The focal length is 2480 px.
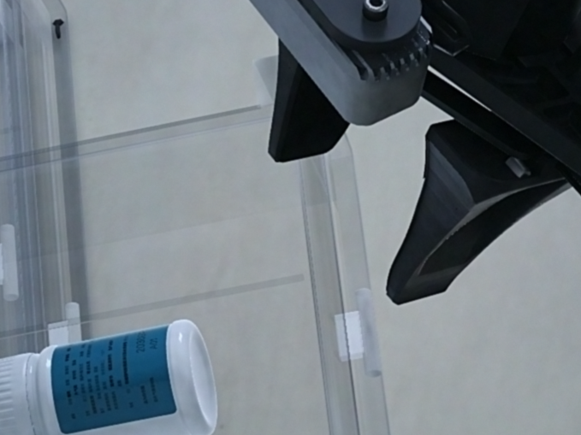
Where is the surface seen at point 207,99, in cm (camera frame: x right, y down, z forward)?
(-3.4, -4.9, 103.1)

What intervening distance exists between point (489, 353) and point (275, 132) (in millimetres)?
257

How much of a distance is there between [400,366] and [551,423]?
64 mm

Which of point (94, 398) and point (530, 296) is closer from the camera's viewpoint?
point (94, 398)

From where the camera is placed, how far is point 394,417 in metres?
0.951

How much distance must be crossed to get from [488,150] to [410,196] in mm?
342

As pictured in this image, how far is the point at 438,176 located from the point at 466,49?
0.127 feet

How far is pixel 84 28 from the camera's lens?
106.0cm

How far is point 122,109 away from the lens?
3.406 ft

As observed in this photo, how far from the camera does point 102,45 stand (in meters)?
1.054

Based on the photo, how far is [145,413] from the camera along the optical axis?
76.3 cm

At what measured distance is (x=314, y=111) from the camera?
2.365 ft

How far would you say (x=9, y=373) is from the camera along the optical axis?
774 millimetres

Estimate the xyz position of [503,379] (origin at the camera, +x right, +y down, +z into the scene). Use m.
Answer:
(0.082, 0.062, 0.948)

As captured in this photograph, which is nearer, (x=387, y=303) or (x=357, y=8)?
(x=357, y=8)

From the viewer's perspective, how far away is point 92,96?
3.425ft

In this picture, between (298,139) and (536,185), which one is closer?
(536,185)
